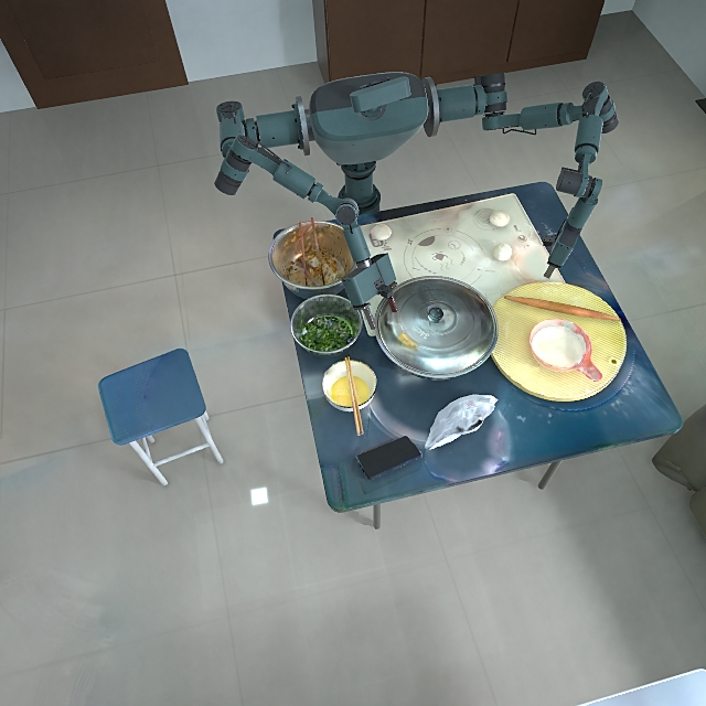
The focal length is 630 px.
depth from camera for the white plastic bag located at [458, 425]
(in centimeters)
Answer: 164 centimeters
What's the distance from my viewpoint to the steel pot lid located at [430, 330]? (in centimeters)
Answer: 173 centimeters
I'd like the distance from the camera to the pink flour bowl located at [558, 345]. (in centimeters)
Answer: 178 centimeters
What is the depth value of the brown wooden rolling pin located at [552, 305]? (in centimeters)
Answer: 187 centimeters
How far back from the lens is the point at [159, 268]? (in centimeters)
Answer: 307 centimeters
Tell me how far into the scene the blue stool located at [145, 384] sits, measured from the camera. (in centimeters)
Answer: 217 centimeters
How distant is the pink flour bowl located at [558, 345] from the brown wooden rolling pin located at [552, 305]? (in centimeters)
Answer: 15 centimeters
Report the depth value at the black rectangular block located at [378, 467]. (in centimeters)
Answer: 165 centimeters
